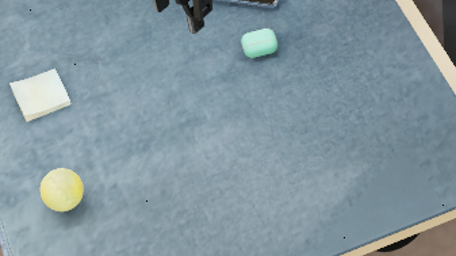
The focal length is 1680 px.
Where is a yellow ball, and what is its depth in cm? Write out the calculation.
Location: (64, 193)
Endpoints: (40, 189), (83, 189)
Apparent size = 83 - 40 = 43 px
True size ≈ 6.2 cm
Distance from the camera = focal length × true size / apparent size = 1680 × 6.2 / 43 = 242.2 cm
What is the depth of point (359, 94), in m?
2.530
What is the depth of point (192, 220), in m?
2.423
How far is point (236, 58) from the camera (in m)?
2.608
